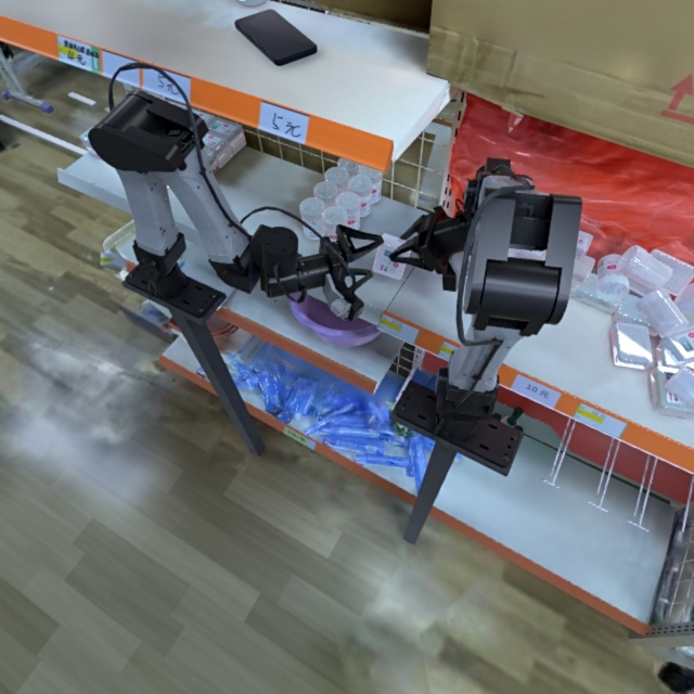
The image puts the black phone at (281, 37) at a depth of 773 millimetres.
The camera is separated from point (535, 261) by 472 millimetres.
The z-distance from the camera to the plastic box at (384, 252) is 855 millimetres.
Weighing the blue pack at (356, 444) against point (214, 107) for camera distance, the nearer is point (214, 107).
The Euclidean distance from the plastic box at (384, 252) to the blue pack at (356, 444) measures 915 millimetres.
Measured from the camera, point (434, 425) is 805 millimetres away.
The distance between the lens and point (587, 61) is 595 millimetres.
Measured from the camera, point (297, 139) is 675 millimetres away.
